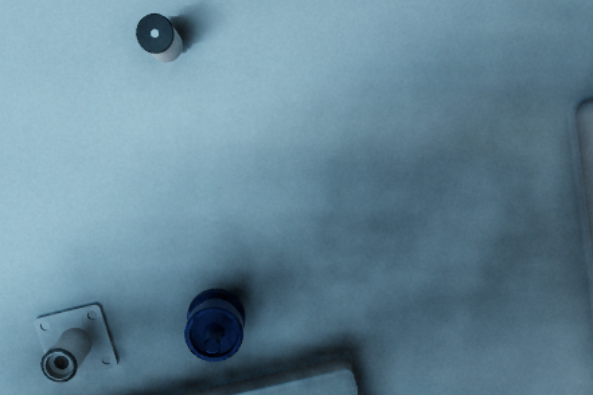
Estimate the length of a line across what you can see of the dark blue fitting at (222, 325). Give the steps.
Actual size: about 1.3 cm
Endpoints: (186, 320), (243, 329)
Apparent size = sqrt((243 - 186)^2 + (329 - 320)^2) = 58 px
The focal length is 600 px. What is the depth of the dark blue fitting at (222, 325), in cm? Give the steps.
Distance = focal length * actual size / apparent size = 600 * 1.3 / 58 = 13.4 cm
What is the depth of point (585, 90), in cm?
14.1
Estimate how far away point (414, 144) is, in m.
0.14
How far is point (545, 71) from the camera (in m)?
0.14
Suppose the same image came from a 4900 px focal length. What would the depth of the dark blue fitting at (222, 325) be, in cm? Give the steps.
Distance = focal length * actual size / apparent size = 4900 * 1.3 / 58 = 109.8 cm
